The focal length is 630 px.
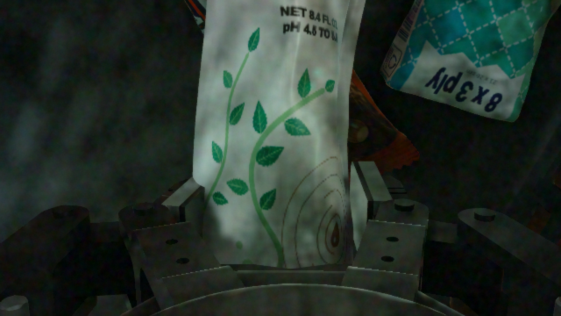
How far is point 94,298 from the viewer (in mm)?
157

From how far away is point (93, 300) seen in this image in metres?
0.157

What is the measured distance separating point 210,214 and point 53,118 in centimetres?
13.1

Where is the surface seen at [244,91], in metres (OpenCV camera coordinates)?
(-0.009, -0.017, 0.166)

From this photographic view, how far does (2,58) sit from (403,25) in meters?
0.163

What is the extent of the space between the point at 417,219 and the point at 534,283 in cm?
3.1

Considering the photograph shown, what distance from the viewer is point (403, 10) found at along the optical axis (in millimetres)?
256

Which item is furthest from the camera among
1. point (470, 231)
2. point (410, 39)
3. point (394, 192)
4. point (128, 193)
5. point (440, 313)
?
point (128, 193)

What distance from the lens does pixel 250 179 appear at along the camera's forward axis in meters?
0.163

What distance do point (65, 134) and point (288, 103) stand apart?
15.0 centimetres

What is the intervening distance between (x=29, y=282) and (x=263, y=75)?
0.240 feet

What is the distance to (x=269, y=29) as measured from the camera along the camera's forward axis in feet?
0.524

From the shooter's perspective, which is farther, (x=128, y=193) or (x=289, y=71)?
(x=128, y=193)

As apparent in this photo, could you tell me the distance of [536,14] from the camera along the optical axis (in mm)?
224

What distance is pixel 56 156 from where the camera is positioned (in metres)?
0.277

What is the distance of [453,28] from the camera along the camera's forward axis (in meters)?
0.226

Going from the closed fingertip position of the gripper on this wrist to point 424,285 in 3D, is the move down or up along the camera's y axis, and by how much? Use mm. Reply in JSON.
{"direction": "down", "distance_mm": 19}

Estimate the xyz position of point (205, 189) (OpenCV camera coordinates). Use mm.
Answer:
(-20, 8, 173)

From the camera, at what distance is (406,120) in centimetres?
26.9

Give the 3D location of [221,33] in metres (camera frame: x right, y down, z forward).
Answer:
(-0.016, -0.034, 0.175)

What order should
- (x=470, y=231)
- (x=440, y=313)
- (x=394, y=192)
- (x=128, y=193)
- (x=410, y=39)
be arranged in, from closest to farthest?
(x=440, y=313) → (x=470, y=231) → (x=394, y=192) → (x=410, y=39) → (x=128, y=193)

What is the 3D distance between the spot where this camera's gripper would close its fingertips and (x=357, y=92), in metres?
0.064

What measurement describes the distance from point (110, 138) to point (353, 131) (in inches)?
4.19

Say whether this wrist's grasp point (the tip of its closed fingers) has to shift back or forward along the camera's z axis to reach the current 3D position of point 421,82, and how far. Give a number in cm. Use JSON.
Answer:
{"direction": "forward", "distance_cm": 3.8}

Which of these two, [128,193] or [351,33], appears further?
[128,193]

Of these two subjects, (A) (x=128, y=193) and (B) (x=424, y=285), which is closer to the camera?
(B) (x=424, y=285)

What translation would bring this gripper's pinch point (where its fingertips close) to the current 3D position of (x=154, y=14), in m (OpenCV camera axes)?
(-0.053, -0.070, 0.061)
